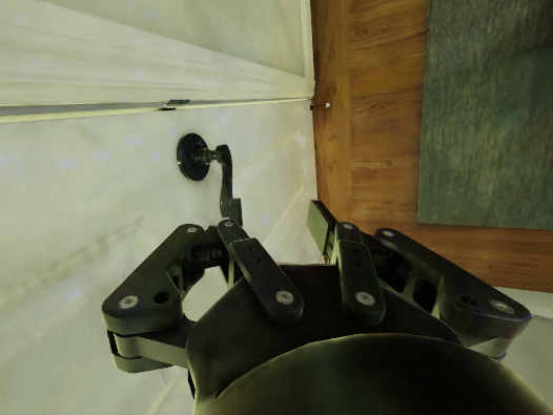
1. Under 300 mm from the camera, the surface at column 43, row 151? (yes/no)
yes
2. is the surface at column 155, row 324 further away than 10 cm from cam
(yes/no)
no
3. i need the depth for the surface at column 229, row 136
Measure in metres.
about 0.400 m
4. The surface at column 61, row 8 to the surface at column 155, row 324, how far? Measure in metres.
about 0.226 m
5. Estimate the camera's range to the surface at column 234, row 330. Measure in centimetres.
about 6.9 cm
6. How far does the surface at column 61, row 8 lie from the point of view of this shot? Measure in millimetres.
about 142 mm
